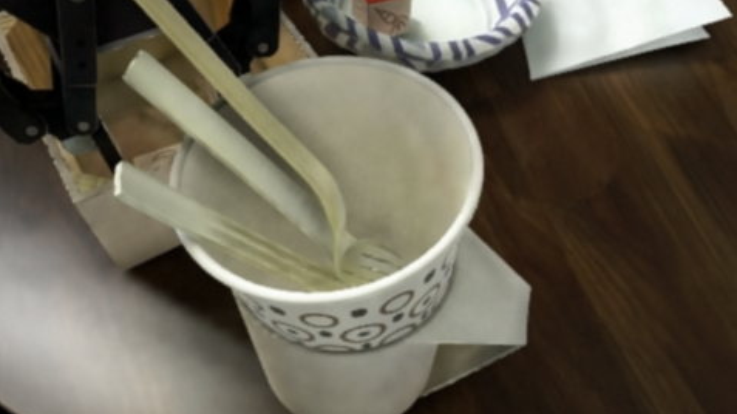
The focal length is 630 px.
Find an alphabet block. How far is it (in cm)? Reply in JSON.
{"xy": [391, 3], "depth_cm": 38.2}
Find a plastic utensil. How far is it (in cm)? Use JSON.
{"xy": [278, 186], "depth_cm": 20.3}
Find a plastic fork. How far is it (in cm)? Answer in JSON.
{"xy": [271, 125], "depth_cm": 19.4}
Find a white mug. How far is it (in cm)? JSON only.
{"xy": [354, 382], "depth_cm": 22.2}
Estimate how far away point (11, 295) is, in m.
0.314
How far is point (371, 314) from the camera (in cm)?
17.6
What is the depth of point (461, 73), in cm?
40.0
